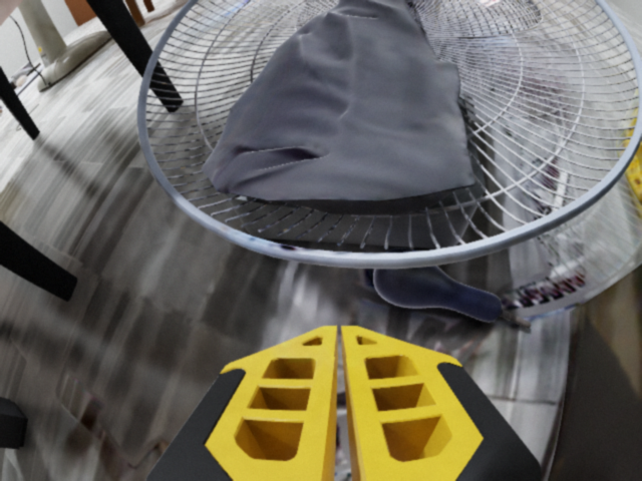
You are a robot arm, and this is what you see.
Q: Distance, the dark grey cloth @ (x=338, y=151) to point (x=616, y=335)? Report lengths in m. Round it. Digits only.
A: 0.20
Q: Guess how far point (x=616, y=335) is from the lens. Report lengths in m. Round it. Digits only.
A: 0.11
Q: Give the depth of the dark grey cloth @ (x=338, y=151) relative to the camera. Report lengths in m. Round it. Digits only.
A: 0.15
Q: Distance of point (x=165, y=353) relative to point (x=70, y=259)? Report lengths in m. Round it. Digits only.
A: 0.19
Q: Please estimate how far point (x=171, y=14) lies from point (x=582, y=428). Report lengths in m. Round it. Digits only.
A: 1.32
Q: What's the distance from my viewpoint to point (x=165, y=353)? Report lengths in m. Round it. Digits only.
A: 0.20
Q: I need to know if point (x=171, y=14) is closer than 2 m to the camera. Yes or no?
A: yes
